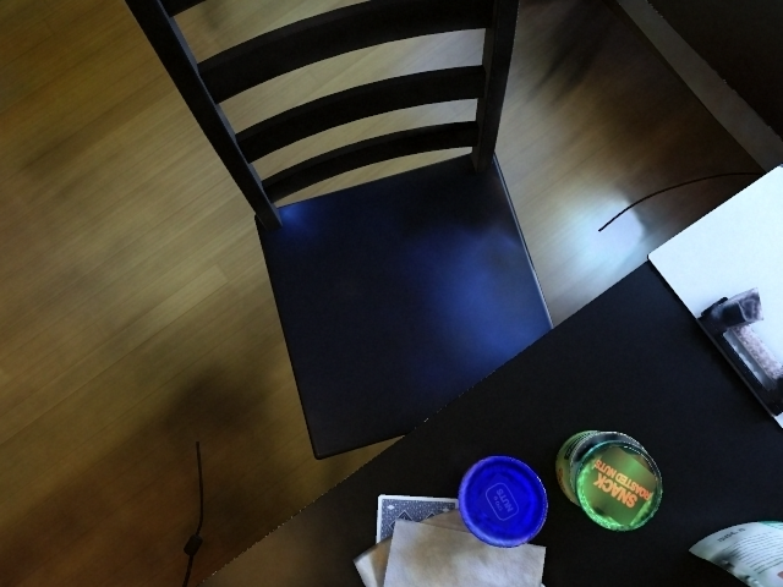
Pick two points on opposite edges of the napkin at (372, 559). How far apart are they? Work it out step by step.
True size ~ 3.3 cm
Edge pixels: (357, 556), (387, 562)
Apparent size = sqrt((387 - 357)**2 + (562 - 556)**2) = 31 px
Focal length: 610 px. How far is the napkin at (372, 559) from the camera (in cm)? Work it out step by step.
Depth = focal length * true size / apparent size = 610 * 3.3 / 31 = 64.9 cm
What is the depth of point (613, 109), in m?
1.55
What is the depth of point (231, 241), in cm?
151.6
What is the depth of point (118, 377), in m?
1.46
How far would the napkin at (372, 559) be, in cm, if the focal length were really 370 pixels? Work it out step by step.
Depth = focal length * true size / apparent size = 370 * 3.3 / 31 = 39.4 cm
